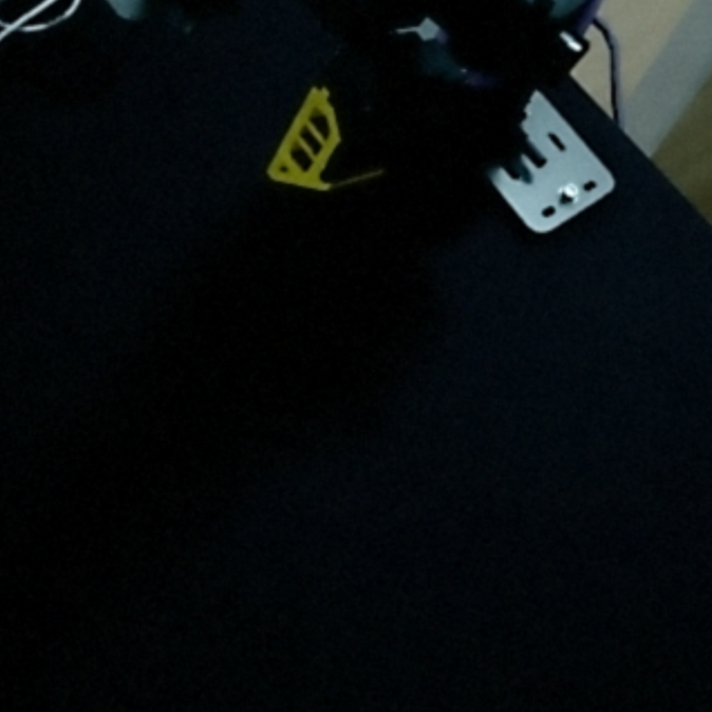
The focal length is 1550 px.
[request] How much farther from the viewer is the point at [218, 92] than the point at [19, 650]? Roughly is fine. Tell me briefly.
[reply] The point at [218, 92] sits deeper in the scene than the point at [19, 650], by 15 centimetres.
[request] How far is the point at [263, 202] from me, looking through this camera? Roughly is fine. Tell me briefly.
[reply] From where the picture was taken, the point at [263, 202] is about 91 centimetres away.
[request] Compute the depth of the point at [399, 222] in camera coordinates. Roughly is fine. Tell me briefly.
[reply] Along the camera's viewing axis, the point at [399, 222] is 92 centimetres out.
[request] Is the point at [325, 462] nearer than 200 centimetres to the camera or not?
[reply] yes
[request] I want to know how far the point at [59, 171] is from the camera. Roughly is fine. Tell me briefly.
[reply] The range from the camera to the point at [59, 171] is 89 centimetres.
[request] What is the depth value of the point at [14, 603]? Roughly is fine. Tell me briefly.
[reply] The point at [14, 603] is at a depth of 79 centimetres.
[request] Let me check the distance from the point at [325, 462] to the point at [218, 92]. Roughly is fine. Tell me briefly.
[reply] The point at [325, 462] and the point at [218, 92] are 24 centimetres apart.
